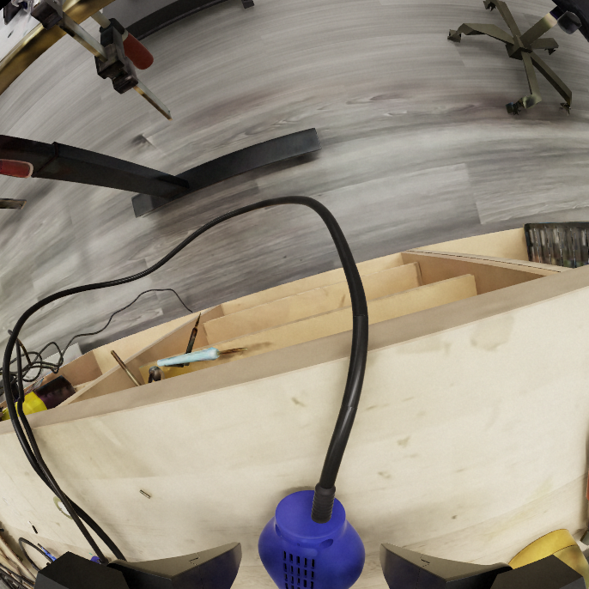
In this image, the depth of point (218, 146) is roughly 1011 millimeters.
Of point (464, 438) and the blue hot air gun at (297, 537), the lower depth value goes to the blue hot air gun at (297, 537).
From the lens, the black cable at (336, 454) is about 103 millimeters away.
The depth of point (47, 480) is 140 millimeters.
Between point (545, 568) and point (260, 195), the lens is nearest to point (545, 568).
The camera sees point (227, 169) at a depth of 935 millimeters.
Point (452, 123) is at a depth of 910 millimeters.
